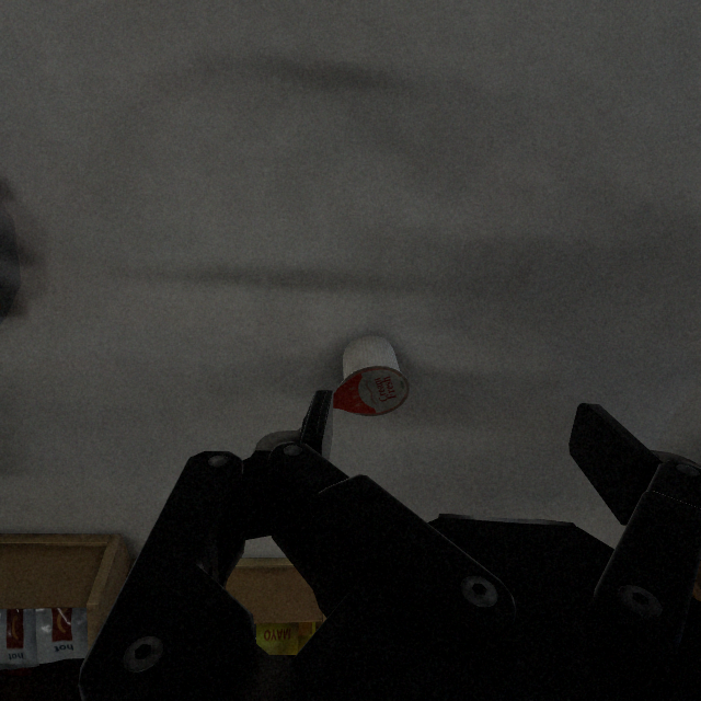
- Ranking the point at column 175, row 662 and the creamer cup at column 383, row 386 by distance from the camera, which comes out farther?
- The creamer cup at column 383, row 386 sits farther back.
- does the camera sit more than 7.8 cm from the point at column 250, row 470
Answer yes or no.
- Yes
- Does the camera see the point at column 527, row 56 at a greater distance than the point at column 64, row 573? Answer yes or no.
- No
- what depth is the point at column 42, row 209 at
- It's about 17.6 cm away.
